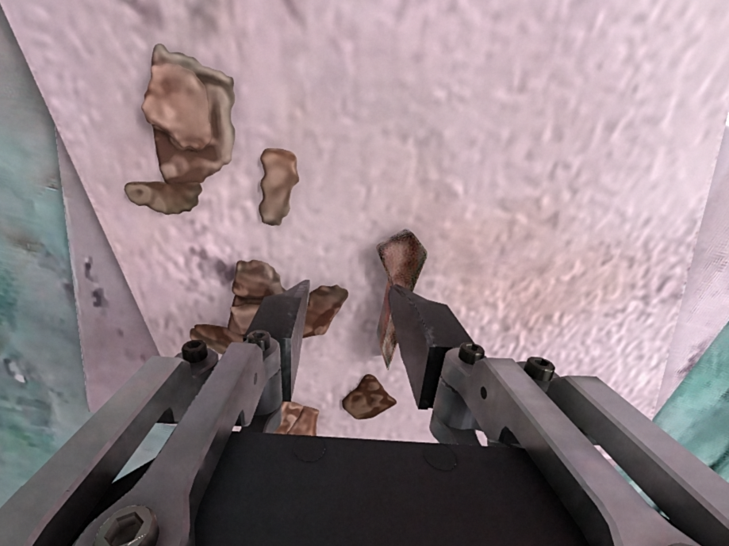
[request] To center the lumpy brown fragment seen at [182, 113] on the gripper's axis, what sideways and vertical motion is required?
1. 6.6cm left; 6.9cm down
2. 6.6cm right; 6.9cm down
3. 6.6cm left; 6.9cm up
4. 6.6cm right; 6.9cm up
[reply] 3.
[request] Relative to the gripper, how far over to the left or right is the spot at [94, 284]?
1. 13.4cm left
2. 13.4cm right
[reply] 1.
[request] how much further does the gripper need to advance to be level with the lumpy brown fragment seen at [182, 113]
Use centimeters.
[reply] 0.9cm
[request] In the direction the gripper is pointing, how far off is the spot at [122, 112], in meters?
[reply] 0.017m
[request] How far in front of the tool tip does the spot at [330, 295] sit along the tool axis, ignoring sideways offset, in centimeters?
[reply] 1.5cm
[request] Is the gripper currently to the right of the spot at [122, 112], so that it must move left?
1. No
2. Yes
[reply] 2.
